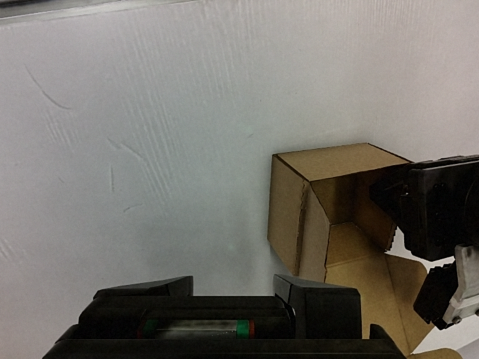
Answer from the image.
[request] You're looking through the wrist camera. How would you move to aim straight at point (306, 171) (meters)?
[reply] 0.06 m right, 0.07 m up
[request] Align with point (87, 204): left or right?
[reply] left
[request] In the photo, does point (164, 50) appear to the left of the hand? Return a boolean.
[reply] true
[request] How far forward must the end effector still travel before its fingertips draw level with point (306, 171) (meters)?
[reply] approx. 0.07 m
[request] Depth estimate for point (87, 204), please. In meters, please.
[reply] approx. 0.24 m
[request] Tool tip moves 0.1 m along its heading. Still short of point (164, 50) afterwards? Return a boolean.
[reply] false
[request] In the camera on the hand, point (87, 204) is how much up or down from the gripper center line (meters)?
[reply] 0.04 m up
